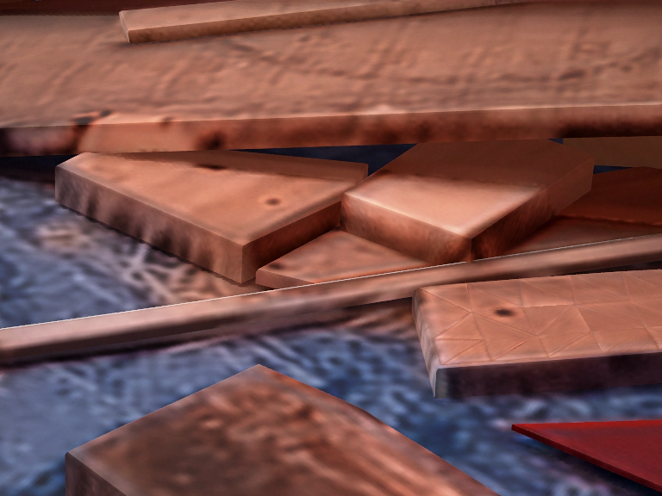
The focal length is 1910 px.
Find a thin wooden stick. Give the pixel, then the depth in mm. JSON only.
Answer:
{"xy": [53, 340], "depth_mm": 400}

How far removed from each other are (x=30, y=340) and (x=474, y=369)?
0.09 metres

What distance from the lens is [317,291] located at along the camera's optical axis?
1.375ft

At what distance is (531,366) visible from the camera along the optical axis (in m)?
0.40

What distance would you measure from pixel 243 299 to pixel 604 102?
3.72 inches

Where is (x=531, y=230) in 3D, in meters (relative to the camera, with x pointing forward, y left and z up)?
(0.454, -0.048, 0.004)

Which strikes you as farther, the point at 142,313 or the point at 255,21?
the point at 255,21

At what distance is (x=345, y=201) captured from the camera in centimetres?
44.6

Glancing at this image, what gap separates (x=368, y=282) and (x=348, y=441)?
2.75 inches

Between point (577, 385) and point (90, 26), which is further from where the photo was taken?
point (90, 26)

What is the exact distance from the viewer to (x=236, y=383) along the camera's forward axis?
375 mm

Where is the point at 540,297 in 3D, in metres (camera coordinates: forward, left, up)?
(0.423, -0.046, -0.011)

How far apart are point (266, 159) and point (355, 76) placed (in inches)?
1.17

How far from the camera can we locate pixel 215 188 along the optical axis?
0.45 m

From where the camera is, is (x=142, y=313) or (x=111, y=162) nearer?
(x=142, y=313)

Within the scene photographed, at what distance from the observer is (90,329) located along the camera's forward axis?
1.322ft

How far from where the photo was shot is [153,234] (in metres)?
0.45

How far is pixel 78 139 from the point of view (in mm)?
463
